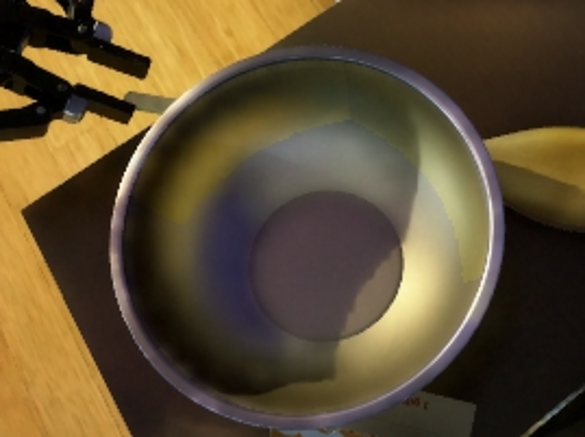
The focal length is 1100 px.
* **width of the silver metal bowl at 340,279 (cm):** 20
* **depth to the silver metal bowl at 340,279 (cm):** 60
